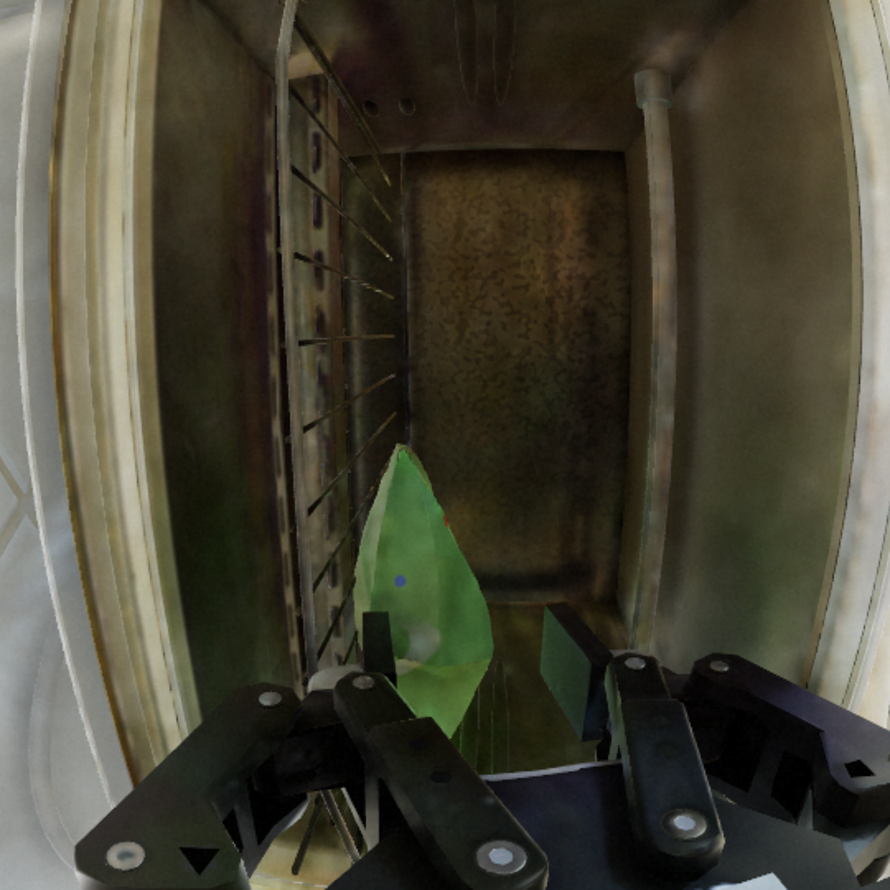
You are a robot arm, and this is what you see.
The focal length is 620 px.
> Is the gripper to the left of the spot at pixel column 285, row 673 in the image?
No.
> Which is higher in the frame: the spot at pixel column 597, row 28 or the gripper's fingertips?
The spot at pixel column 597, row 28.
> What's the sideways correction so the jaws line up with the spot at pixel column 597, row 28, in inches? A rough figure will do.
Right 2 inches.
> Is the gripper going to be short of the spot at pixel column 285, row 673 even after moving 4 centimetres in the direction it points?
Yes.
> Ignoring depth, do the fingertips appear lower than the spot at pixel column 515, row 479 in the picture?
Yes.
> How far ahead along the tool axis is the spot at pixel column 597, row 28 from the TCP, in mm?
15 millimetres.
